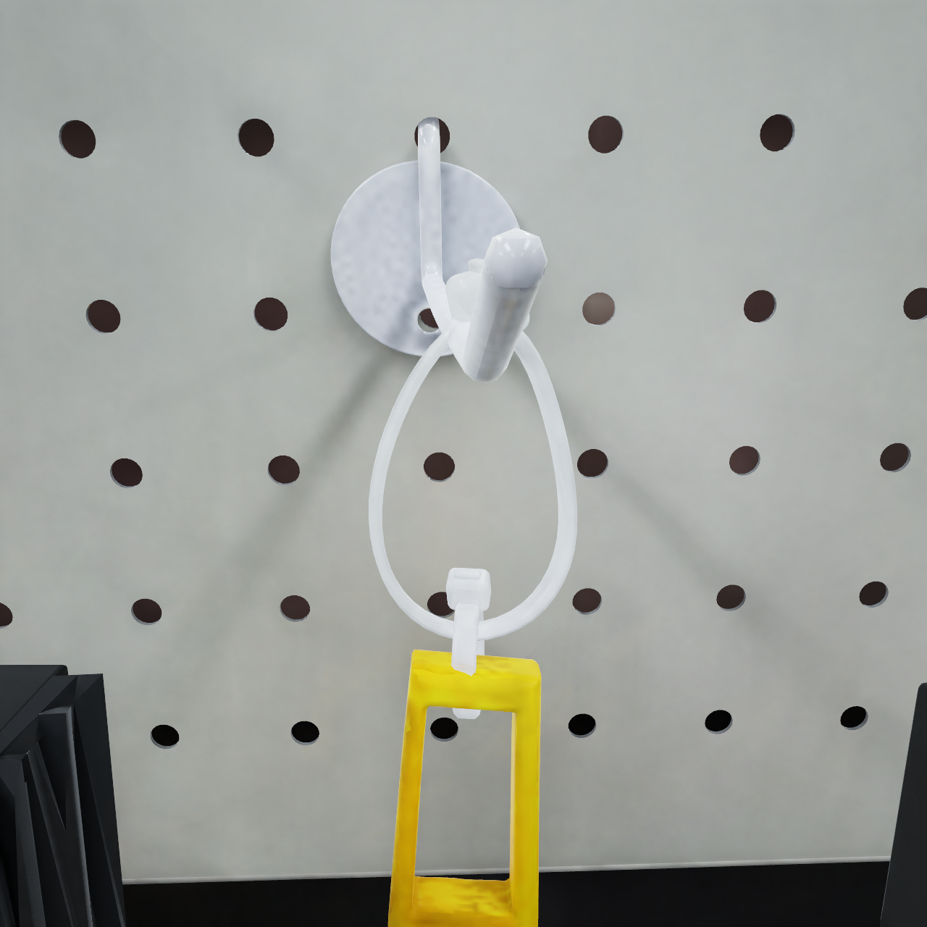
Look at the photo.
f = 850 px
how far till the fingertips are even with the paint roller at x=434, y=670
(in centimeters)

Looks like 0.8 centimeters.

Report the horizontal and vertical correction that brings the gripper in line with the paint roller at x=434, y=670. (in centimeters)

Shift 0.7 centimeters left and 1.0 centimeters up.

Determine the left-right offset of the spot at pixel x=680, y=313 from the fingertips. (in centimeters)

About 3.5 centimeters right.

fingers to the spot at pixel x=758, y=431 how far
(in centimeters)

10.3 centimeters.

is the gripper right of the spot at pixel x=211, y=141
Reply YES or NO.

YES

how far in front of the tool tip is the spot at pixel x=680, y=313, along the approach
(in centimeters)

Roughly 8.6 centimeters.

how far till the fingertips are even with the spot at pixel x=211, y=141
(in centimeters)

Something like 8.2 centimeters.

